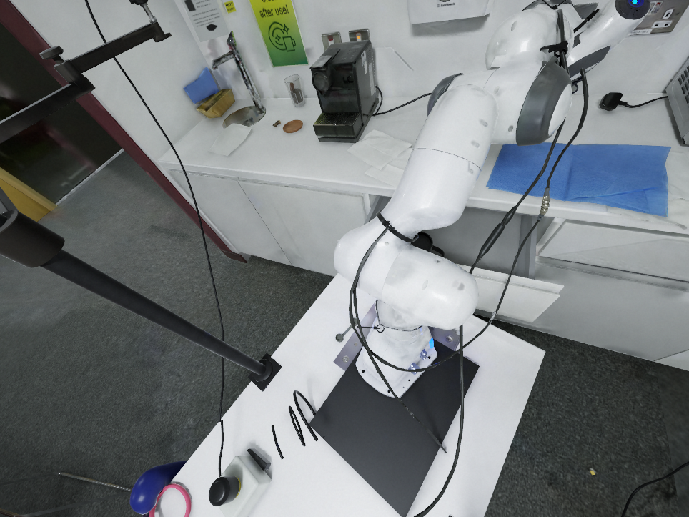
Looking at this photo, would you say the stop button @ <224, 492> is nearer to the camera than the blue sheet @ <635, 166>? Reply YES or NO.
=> YES
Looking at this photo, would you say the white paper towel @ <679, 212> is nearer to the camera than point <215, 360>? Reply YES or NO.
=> YES
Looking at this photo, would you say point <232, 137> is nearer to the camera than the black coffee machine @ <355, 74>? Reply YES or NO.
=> NO
